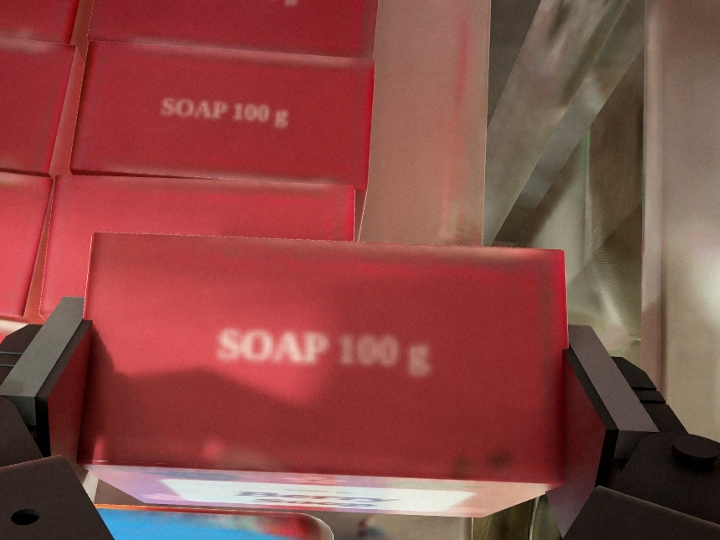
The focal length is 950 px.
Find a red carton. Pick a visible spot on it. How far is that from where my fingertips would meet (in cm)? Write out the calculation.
Where the fingertips would meet: at (321, 363), depth: about 15.5 cm
Red carton: at (353, 398), depth: about 13.6 cm
Forward = object depth - fingertip depth = 13.6 - 15.5 = -1.9 cm
Right of the fingertips: about 0.4 cm
Down from the fingertips: about 0.4 cm
Distance = sqrt(forward^2 + right^2 + down^2) = sqrt((-1.9)^2 + 0.4^2 + 0.4^2) = 2.0 cm
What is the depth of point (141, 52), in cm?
23.4
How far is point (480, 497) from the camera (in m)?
0.156
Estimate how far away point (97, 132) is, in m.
0.228
